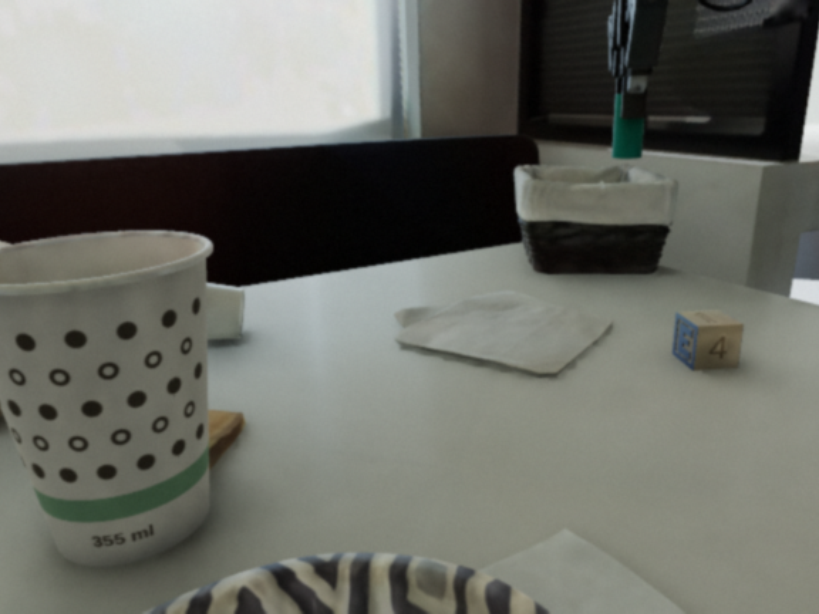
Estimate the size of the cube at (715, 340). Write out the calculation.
Actual size ≈ 4.1 cm
Edge pixels: (674, 340), (742, 340)
Size in pixels = 742 - 674 = 68 px
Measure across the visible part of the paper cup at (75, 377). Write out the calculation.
Actual size ≈ 13.0 cm
Edge pixels: (75, 234), (75, 562)
Size in pixels = 562 - 234 = 328 px
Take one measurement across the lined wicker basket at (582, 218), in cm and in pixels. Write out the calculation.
Actual size ≈ 14.2 cm
Edge pixels: (518, 218), (673, 218)
Size in pixels = 673 - 518 = 155 px
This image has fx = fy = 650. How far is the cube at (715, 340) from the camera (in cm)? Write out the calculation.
Depth = focal length * actual size / size in pixels = 650 * 4.1 / 68 = 39.2 cm
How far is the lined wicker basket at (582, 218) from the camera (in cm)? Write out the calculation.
Depth = focal length * actual size / size in pixels = 650 * 14.2 / 155 = 59.5 cm
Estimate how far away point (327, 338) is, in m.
0.475
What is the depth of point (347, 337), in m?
0.477
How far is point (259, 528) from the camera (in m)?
0.265
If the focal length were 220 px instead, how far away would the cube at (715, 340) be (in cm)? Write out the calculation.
Depth = focal length * actual size / size in pixels = 220 * 4.1 / 68 = 13.3 cm
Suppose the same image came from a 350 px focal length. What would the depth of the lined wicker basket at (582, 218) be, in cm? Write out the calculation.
Depth = focal length * actual size / size in pixels = 350 * 14.2 / 155 = 32.1 cm
